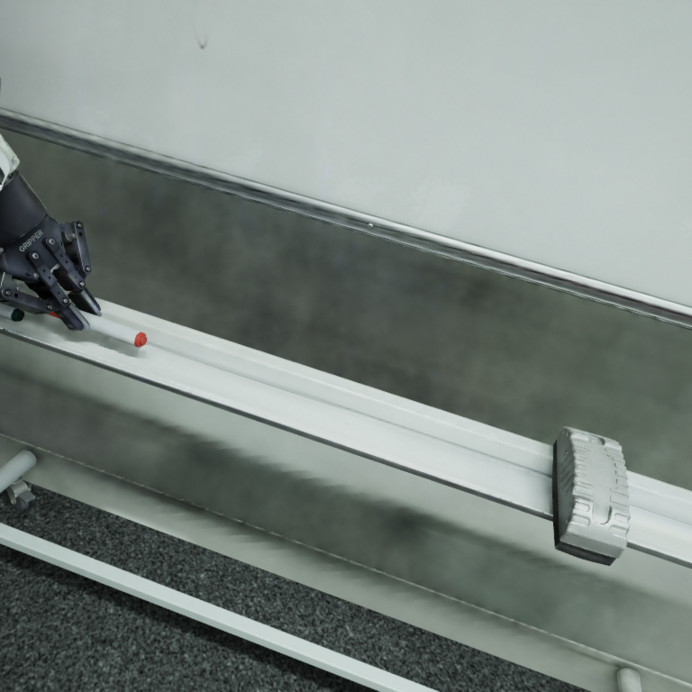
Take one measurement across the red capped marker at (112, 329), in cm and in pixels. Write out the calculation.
Real size ≈ 7.1 cm
Endpoints: (86, 320), (146, 342)
Size in pixels = √((146 − 86)² + (342 − 320)²) = 64 px
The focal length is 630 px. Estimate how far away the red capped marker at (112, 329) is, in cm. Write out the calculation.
Depth = focal length × real size / size in pixels = 630 × 7.1 / 64 = 69.9 cm
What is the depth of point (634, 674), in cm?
116.2
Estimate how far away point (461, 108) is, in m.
0.546
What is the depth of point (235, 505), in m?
1.265
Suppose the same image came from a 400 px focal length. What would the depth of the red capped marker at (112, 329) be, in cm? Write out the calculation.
Depth = focal length × real size / size in pixels = 400 × 7.1 / 64 = 44.4 cm
